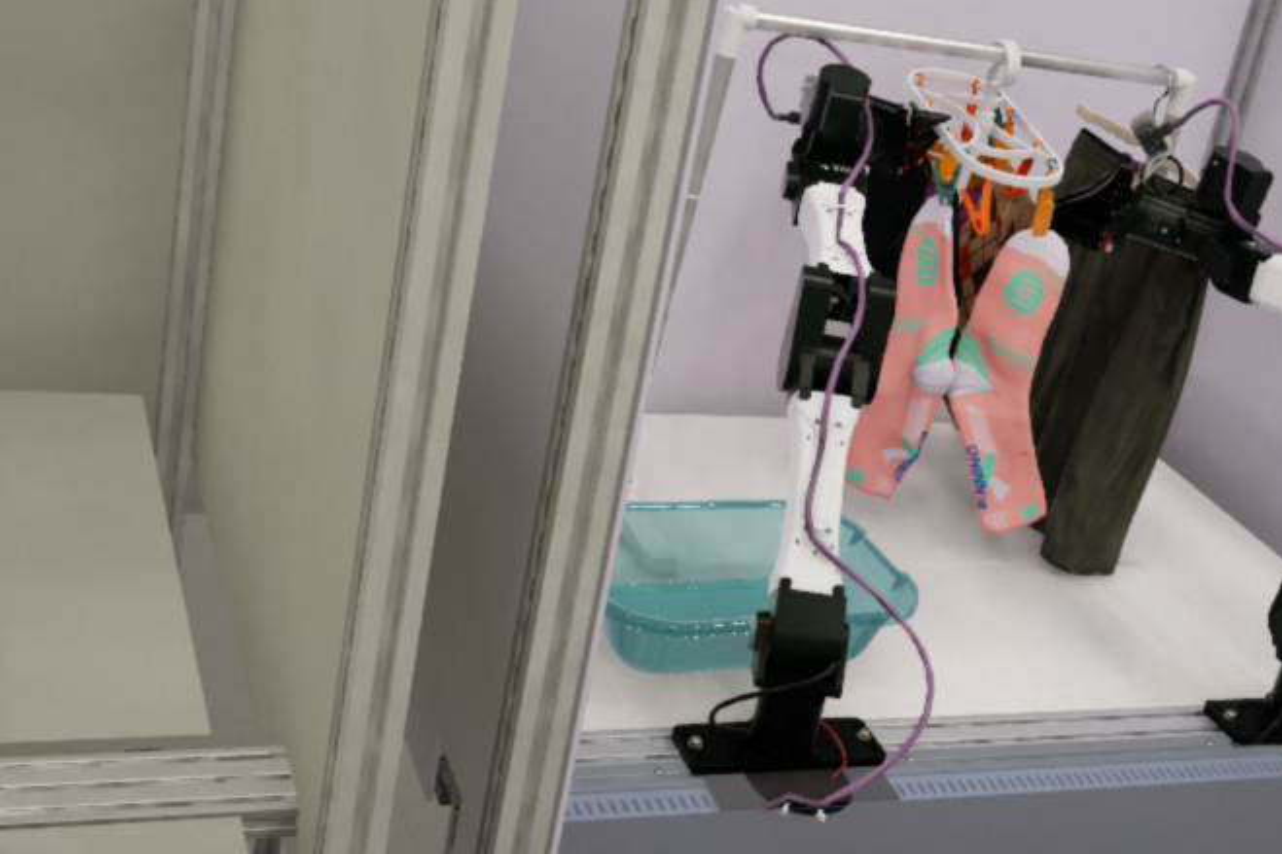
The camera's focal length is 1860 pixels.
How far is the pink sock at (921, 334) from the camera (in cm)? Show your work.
Real size ≈ 34.1 cm
Edges: (877, 496), (951, 229)
Apparent size = √((951 − 877)² + (496 − 229)²) = 277 px
Distance = focal length × real size ÷ apparent size = 1860 × 34.1 ÷ 277 = 229.0 cm
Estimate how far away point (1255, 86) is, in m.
2.58
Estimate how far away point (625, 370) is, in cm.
121.7
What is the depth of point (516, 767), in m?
1.32
